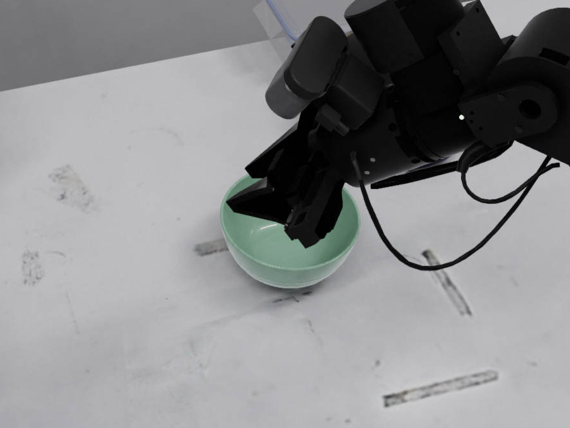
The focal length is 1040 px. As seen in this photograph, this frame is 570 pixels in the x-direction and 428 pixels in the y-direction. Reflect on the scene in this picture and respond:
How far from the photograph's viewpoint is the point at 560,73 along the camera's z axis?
0.57 metres

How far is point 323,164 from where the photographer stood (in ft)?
2.29

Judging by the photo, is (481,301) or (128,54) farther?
(128,54)

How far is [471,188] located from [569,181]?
0.358 feet

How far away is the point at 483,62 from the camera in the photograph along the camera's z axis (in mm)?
620

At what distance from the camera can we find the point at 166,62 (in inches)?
46.88

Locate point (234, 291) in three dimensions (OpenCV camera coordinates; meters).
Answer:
(-0.047, 0.073, 0.976)

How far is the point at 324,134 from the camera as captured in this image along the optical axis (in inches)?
26.88

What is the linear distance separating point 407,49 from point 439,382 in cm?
40.2

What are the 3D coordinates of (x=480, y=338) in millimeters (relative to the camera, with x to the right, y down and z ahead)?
(180, 114, 961)

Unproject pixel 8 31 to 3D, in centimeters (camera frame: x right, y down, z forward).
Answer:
(-44.0, -29.1, 165.1)

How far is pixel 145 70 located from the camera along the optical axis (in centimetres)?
117.9

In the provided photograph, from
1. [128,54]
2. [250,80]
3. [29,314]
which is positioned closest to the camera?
[29,314]

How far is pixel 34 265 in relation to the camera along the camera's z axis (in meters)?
0.98

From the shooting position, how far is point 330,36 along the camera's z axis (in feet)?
2.19

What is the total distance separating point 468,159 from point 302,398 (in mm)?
355

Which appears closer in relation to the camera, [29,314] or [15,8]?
[29,314]

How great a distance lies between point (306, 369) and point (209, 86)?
1.265 ft

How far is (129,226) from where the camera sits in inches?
40.17

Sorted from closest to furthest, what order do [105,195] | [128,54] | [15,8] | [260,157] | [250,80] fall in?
[260,157] < [105,195] < [250,80] < [15,8] < [128,54]

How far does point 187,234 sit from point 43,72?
2.696ft

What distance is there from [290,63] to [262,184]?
10.6 centimetres

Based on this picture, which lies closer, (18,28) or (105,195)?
(105,195)
